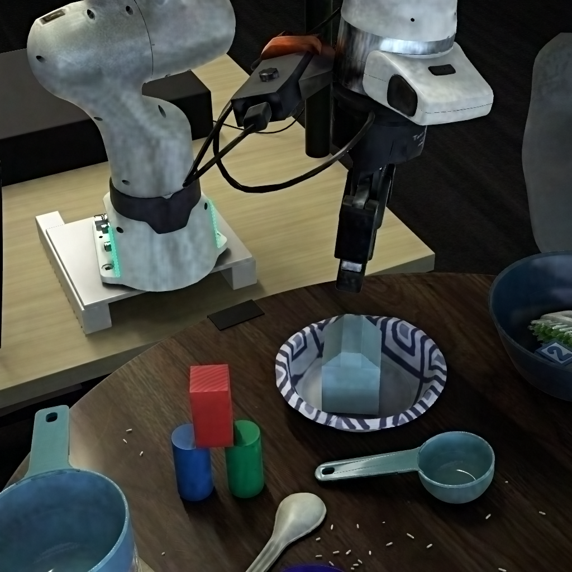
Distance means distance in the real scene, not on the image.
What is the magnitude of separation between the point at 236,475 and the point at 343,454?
0.102 metres

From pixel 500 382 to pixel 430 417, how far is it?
0.264ft

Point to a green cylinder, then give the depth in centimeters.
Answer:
[240,457], 77.3 centimeters

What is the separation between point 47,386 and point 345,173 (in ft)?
2.130

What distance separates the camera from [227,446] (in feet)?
2.508

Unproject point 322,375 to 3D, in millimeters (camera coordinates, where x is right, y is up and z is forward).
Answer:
(31, -76, 847)

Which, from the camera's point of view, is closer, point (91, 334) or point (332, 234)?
point (91, 334)

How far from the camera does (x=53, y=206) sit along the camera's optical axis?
1.623 meters

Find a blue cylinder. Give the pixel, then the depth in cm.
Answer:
(189, 458), 77.0 cm

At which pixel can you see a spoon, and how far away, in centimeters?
(302,513), 77.3 centimeters

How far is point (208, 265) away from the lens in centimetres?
136.4

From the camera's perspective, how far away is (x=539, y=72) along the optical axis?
220.4cm

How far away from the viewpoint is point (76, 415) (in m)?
0.882

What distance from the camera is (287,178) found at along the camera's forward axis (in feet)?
5.500

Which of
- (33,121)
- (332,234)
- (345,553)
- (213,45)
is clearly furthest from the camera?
(33,121)

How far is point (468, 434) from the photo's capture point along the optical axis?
80.4 cm

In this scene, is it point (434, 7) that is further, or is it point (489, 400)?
point (489, 400)

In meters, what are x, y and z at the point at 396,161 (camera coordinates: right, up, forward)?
(0.086, 0.097, 0.768)

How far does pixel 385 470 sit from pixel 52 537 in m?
0.294

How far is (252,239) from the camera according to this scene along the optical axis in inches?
60.39

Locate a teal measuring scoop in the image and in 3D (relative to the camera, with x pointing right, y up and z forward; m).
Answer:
(460, 468), at (0.144, -0.151, 0.815)
